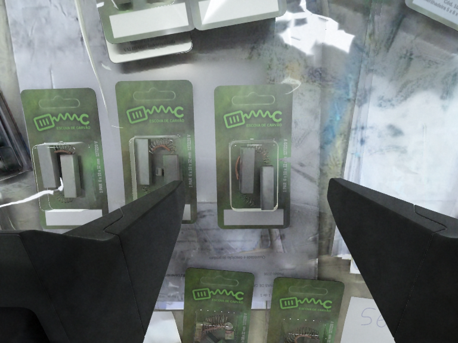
Aligning with the spot at (x=48, y=87). Lateral correction? Vertical correction, in millimetres? Just the number. Use signs: + is left and up.
[144, 36]
Aligning with the spot at (x=274, y=275). Lateral correction? Vertical correction, in millimetres? Just the number. Use signs: + is left and up.
[-23, -102]
Aligning with the spot at (x=295, y=269). Lateral correction? Vertical correction, in millimetres? Just the number. Positive means left and up.
[-39, -97]
am i left of the green blister card seen at (x=67, y=168)
True or false?
false
What is the projected distance from the fingertips to the green blister card seen at (x=67, y=168) along the approach direction, in millimetres? Just the number.
59
If we only count the gripper's forward direction, how far is the spot at (x=295, y=269) from the fingertips, in millimetres? Just the number.
50
